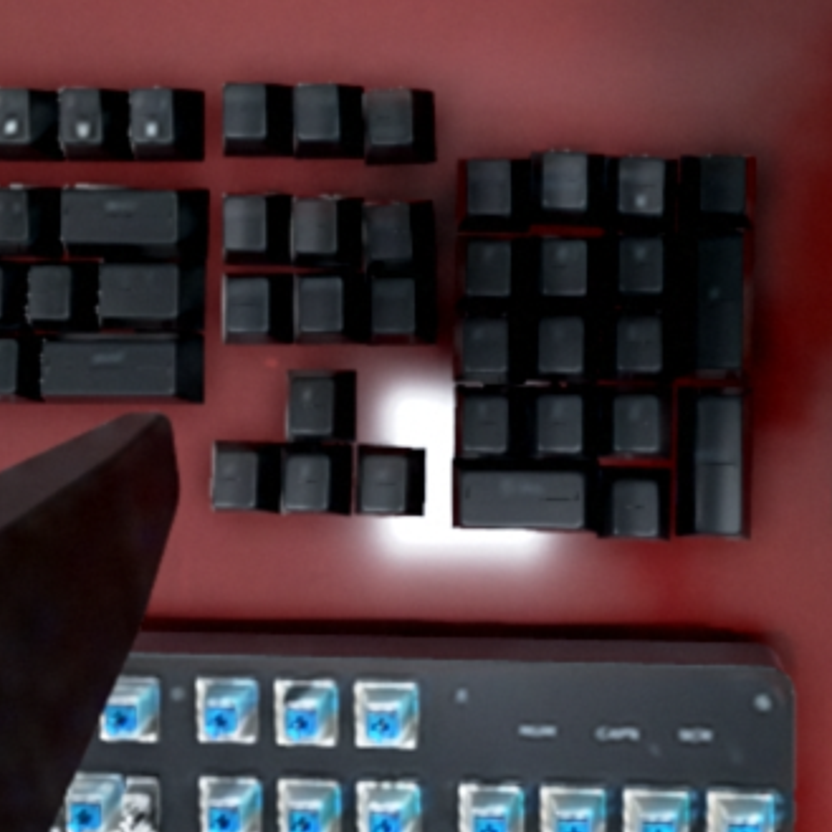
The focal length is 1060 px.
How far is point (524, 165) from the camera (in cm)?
26.1
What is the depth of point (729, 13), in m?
0.261
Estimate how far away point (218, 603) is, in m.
0.272
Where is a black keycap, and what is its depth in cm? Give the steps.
Pixel: (476, 350)
Endpoints: (452, 346), (526, 346)
Span in pixels = 526 − 452 = 74 px
True span ≈ 1.8 cm
Distance from the camera = focal length × true span / span in pixels = 1060 × 1.8 / 74 = 25.8 cm
